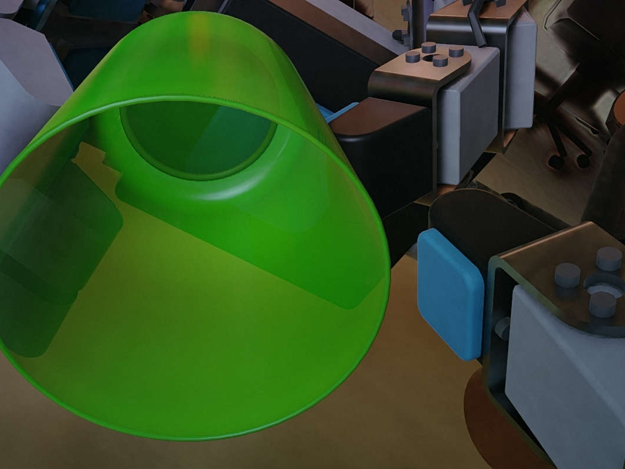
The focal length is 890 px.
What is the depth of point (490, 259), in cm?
15.2
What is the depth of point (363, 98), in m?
0.314
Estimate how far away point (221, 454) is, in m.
0.463
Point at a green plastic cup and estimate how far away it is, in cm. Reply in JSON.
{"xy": [260, 240], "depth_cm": 23.2}
